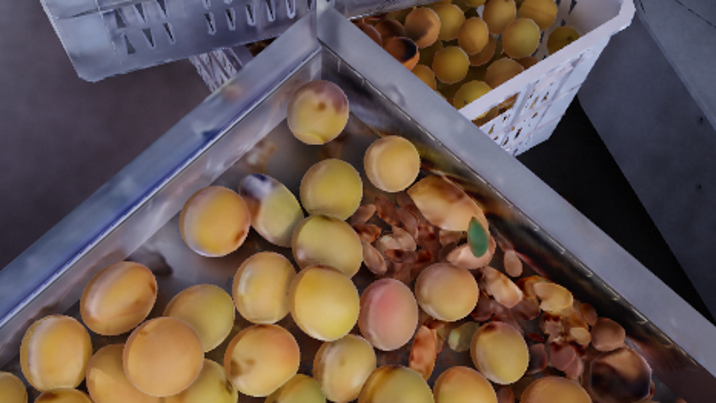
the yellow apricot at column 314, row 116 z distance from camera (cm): 55
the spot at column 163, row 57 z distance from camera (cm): 74
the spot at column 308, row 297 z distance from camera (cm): 49
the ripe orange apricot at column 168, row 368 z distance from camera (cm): 46
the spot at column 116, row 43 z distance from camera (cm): 70
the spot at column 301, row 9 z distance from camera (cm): 74
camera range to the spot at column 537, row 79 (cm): 78
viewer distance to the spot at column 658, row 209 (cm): 94
